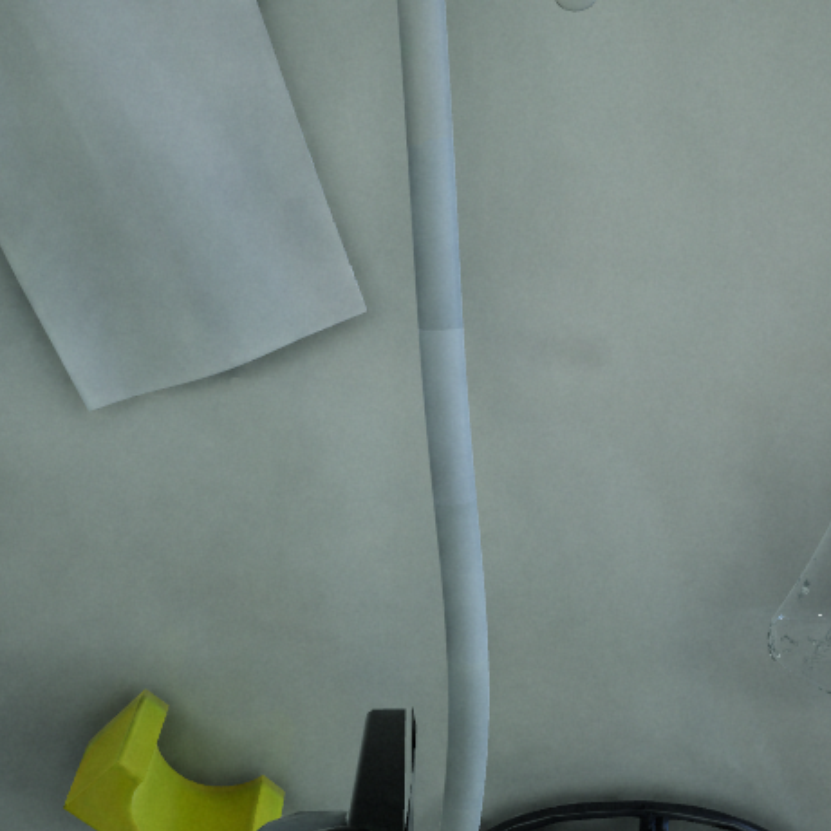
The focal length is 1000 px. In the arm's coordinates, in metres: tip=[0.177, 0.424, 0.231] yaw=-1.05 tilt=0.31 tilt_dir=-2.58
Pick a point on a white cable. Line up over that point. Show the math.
White cable: at (439, 387)
Spot straight below the gripper: (537, 417)
Gap right in the picture ≈ -0.030 m
Gap up in the picture ≈ 0.039 m
Picture right, in the arm's axes = (cos(yaw), sin(yaw)) = (cos(-1.05), sin(-1.05)) = (0.498, -0.867)
Picture up, in the arm's axes = (-sin(yaw), cos(yaw)) = (0.867, 0.498)
Move = gap right * picture right + gap up * picture up = -0.030 * (0.498, -0.867) + 0.039 * (0.867, 0.498) = (0.019, 0.045) m
Goal = tip + move = (0.177, 0.424) + (0.019, 0.045) = (0.196, 0.469) m
Length of the move = sqrt(0.019^2 + 0.045^2) = 0.049 m
Lined up before moving (within 0.02 m)? 0.049 >= 0.02, so no
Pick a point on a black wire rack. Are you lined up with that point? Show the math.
Black wire rack: at (651, 819)
Spot straight below the gripper: (537, 417)
Gap right in the picture ≈ 0.045 m
Gap up in the picture ≈ -0.141 m
Picture right, in the arm's axes = (cos(yaw), sin(yaw)) = (cos(-1.05), sin(-1.05)) = (0.498, -0.867)
Picture up, in the arm's axes = (-sin(yaw), cos(yaw)) = (0.867, 0.498)
Move = gap right * picture right + gap up * picture up = 0.045 * (0.498, -0.867) + (-0.141) * (0.867, 0.498) = (-0.100, -0.109) m
Goal = tip + move = (0.177, 0.424) + (-0.100, -0.109) = (0.077, 0.315) m
Length of the move = sqrt((-0.100)^2 + (-0.109)^2) = 0.148 m
Lined up (within 0.02 m)? 0.148 >= 0.02, so no
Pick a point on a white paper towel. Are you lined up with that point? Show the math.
White paper towel: at (183, 237)
Spot straight below the gripper: (537, 417)
Gap right in the picture ≈ -0.094 m
Gap up in the picture ≈ 0.052 m
Picture right, in the arm's axes = (cos(yaw), sin(yaw)) = (cos(-1.05), sin(-1.05)) = (0.498, -0.867)
Picture up, in the arm's axes = (-sin(yaw), cos(yaw)) = (0.867, 0.498)
Move = gap right * picture right + gap up * picture up = -0.094 * (0.498, -0.867) + 0.052 * (0.867, 0.498) = (-0.002, 0.107) m
Goal = tip + move = (0.177, 0.424) + (-0.002, 0.107) = (0.175, 0.531) m
Length of the move = sqrt((-0.002)^2 + 0.107^2) = 0.107 m
Lined up (within 0.02 m)? 0.107 >= 0.02, so no
